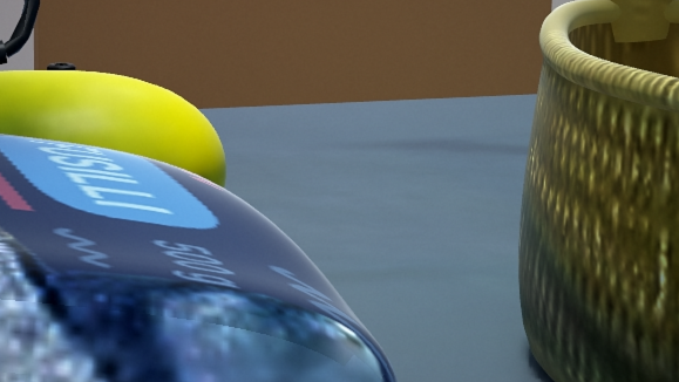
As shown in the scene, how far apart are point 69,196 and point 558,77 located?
0.13 metres

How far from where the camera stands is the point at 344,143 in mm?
879

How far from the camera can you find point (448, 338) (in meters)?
0.61

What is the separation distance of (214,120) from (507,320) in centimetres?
31.8

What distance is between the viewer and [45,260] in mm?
432

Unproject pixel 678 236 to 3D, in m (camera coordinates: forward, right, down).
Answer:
(0.496, 0.069, 0.009)

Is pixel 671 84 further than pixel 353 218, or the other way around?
pixel 353 218

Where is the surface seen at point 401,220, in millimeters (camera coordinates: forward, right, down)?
(747, 19, 9)

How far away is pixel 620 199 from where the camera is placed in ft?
1.68

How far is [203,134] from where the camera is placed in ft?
2.14

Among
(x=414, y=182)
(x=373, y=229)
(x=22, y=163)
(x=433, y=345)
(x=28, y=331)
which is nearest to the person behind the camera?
(x=28, y=331)

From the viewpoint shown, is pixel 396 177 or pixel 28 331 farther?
pixel 396 177

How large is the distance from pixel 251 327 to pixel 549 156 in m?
0.14

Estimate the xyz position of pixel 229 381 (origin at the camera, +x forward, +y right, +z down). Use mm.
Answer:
(420, -19, 33)

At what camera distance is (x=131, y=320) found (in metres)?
0.42

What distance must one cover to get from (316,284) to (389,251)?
241 mm

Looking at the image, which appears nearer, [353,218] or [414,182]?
[353,218]

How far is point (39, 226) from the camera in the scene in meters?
0.45

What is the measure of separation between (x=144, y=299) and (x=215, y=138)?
234 mm

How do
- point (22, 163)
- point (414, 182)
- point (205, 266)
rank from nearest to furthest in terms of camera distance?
point (205, 266) → point (22, 163) → point (414, 182)

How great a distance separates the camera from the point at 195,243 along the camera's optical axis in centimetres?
46.2

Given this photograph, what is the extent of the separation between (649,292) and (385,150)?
0.36 meters

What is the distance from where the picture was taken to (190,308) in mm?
426
